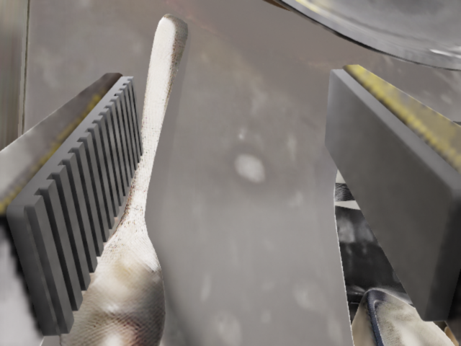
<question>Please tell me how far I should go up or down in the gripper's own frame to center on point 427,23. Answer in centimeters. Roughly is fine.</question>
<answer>up by 1 cm</answer>
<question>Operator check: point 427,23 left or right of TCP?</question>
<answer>right</answer>
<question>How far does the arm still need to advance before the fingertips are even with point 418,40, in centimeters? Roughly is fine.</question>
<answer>7 cm</answer>
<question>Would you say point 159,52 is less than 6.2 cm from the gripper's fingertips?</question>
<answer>no</answer>
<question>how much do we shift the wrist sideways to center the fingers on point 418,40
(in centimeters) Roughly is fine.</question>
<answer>right by 8 cm</answer>
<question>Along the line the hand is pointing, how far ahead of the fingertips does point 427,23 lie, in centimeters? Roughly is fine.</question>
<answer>8 cm</answer>
